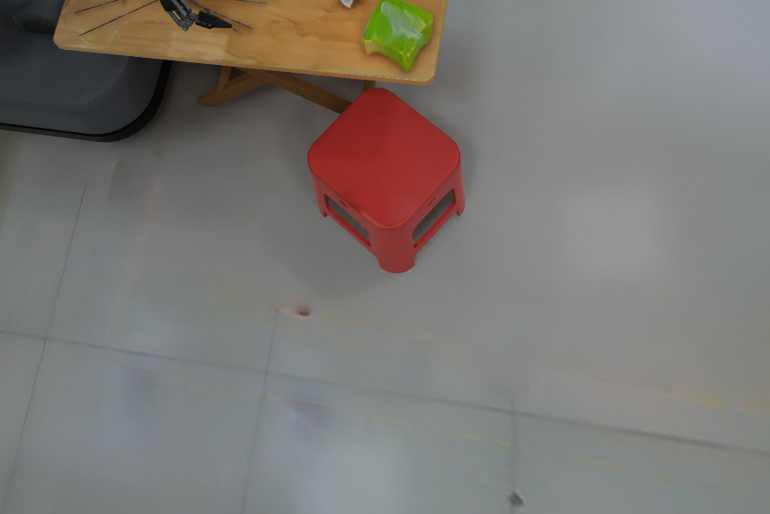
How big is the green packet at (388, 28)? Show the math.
Actual size ≈ 10.9 cm
Opposite edges: (368, 20), (424, 44)
Size in pixels = √((424 − 368)² + (44 − 20)²) = 61 px
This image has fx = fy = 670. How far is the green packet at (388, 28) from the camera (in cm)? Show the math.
Depth = focal length × actual size ÷ size in pixels = 670 × 10.9 ÷ 61 = 119.7 cm
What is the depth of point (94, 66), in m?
1.636
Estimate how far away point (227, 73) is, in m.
1.755
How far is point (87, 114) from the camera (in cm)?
166.2
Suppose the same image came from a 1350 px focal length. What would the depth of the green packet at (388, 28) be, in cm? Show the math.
Depth = focal length × actual size ÷ size in pixels = 1350 × 10.9 ÷ 61 = 241.2 cm
